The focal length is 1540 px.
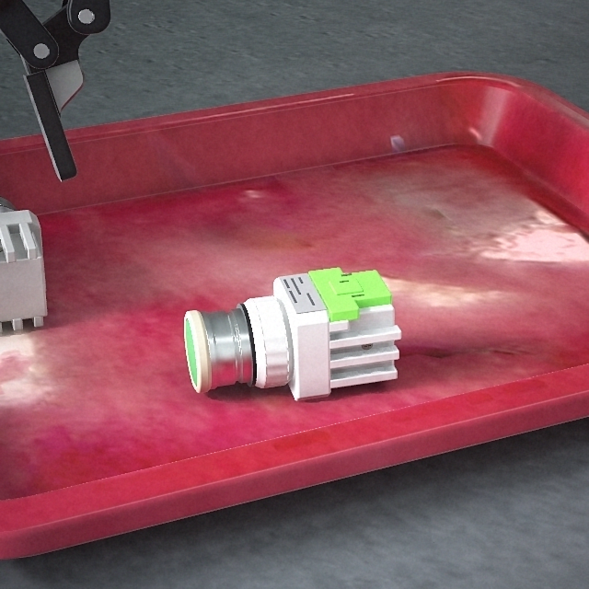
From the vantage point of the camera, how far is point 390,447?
0.41m

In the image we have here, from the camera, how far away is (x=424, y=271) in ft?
1.83

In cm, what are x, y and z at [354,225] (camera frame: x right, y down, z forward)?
(2.3, -2.7, 59.3)

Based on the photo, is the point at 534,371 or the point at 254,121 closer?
the point at 534,371

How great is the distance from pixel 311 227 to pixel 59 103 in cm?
11.6

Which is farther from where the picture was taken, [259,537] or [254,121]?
[254,121]

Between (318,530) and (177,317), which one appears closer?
(318,530)

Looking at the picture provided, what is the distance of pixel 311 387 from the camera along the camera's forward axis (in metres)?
0.47

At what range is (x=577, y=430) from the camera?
1.543ft

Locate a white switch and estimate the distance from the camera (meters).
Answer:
(346,312), 0.466 meters

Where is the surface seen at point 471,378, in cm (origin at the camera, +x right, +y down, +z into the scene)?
(5.6, 2.7, 49.0)

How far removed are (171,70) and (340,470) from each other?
0.39 meters

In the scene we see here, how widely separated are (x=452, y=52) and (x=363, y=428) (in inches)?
15.97

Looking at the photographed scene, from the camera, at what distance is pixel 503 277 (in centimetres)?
55.3

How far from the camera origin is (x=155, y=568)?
0.41m

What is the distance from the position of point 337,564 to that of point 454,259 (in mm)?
183

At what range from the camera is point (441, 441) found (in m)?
0.42

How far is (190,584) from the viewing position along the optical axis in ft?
1.33
